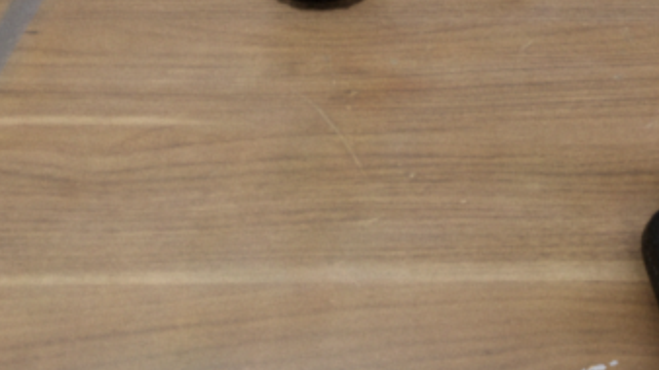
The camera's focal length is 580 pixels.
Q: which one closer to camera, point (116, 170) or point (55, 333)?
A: Point (55, 333)
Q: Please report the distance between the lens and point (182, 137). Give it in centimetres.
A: 36.2 cm
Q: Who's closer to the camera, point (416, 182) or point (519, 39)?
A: Point (416, 182)
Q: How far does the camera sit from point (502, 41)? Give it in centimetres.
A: 38.8 cm
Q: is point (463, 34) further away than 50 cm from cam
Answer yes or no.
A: No
